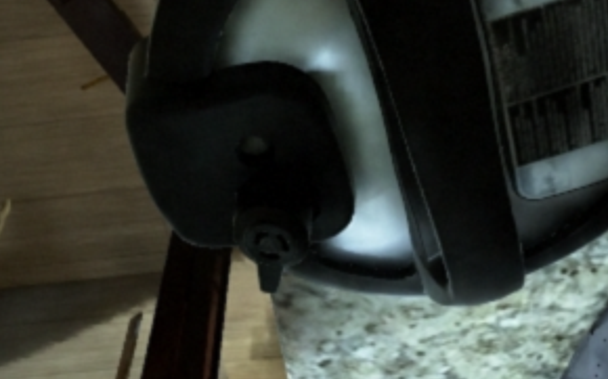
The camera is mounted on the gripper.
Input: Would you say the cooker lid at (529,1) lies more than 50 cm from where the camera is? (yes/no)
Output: no
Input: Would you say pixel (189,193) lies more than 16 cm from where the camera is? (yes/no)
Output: yes
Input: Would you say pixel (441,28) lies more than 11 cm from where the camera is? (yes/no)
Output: yes
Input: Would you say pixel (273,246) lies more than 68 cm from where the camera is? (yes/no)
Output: no
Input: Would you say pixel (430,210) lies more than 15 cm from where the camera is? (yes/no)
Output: yes
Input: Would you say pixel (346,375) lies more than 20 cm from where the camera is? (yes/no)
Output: yes
